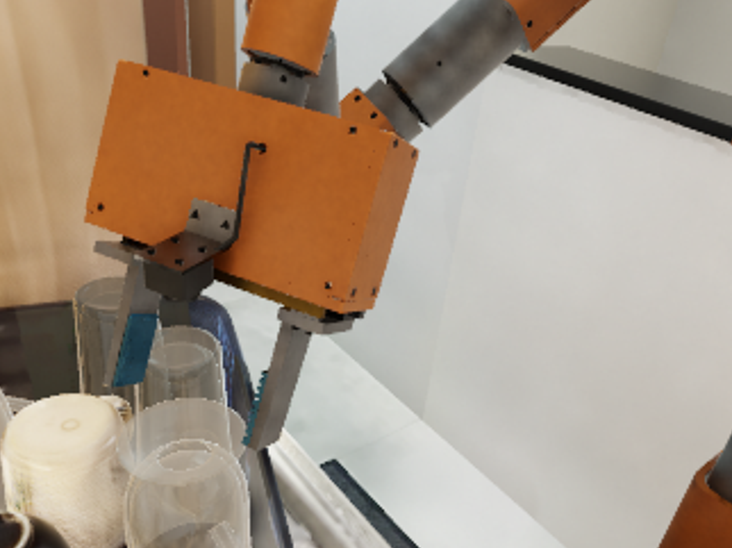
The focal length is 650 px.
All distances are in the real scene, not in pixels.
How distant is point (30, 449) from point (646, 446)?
119.4 centimetres

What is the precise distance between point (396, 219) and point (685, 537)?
394mm

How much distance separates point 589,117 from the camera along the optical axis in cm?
123.0

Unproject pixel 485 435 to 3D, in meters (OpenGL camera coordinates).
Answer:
(0.320, -0.427, -1.675)

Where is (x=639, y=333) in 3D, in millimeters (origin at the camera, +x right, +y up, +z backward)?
(542, -117, -1233)

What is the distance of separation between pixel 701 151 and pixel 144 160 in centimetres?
99.7

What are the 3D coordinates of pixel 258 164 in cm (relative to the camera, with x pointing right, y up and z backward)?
(-5.0, 5.2, -32.8)

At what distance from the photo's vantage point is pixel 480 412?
1670 mm

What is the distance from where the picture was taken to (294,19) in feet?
1.074

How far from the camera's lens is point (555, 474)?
1497mm

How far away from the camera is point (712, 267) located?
1.089m

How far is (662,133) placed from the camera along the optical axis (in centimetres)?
111.7

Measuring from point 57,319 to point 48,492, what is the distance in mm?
162

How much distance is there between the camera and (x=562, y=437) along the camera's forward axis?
1.455 m

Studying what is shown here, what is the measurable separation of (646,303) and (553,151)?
1.177 feet

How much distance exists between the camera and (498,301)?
1.530 meters

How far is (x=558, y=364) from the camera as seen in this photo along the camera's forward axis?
1421 mm
